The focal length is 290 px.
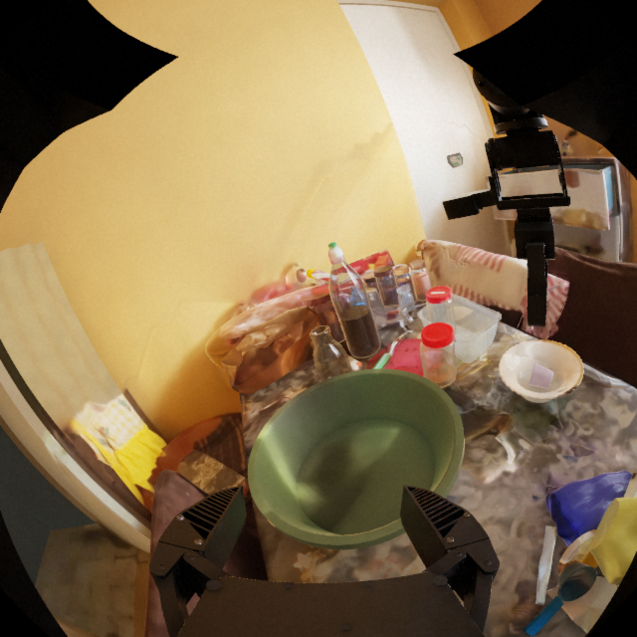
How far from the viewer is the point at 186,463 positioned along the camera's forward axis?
0.809 metres

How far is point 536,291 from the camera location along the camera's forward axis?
0.942ft

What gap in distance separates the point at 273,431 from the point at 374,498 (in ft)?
0.602

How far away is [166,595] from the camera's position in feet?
0.186

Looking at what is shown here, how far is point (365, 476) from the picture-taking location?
1.217 feet

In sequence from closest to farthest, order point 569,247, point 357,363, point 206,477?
1. point 357,363
2. point 206,477
3. point 569,247

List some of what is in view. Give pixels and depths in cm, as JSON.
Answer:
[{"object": "white bowl", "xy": [569, 368], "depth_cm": 34.0}, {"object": "bottle", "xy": [351, 308], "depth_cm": 59.4}, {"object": "green basin", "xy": [409, 430], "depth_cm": 41.9}, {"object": "small glass jar", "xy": [331, 361], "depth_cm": 53.7}]

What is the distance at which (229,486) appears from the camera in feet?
2.182

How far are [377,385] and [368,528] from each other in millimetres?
227

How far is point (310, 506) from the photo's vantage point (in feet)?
1.153

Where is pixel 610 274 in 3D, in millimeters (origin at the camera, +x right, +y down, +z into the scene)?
(683, -104, 415)

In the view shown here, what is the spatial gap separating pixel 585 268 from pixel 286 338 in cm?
79.0

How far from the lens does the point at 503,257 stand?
2.121 ft

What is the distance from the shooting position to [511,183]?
87.3 centimetres

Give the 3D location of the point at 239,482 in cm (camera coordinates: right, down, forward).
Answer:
(-21.4, 44.3, 67.1)

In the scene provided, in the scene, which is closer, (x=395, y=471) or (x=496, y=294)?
(x=395, y=471)

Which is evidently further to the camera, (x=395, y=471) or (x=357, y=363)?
(x=357, y=363)

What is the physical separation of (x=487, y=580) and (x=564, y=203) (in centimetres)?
36.7
